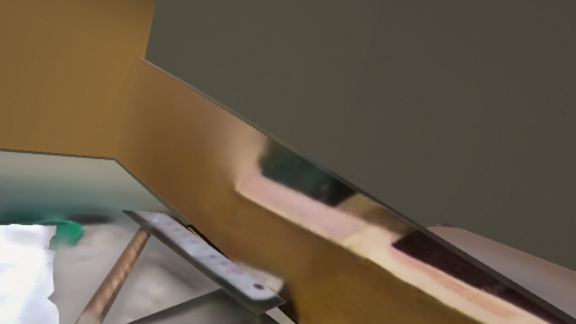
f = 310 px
Depth to the point at (x=48, y=257), please. Answer: Roughly 14.7 centimetres from the viewpoint.
Depth to the brown rod at pixel (x=94, y=316), please. Answer: Roughly 12.4 centimetres from the viewpoint.
Depth to the point at (x=31, y=288), please. Answer: Roughly 12.8 centimetres from the viewpoint.
Depth to the point at (x=34, y=229), please. Answer: Roughly 16.9 centimetres from the viewpoint.
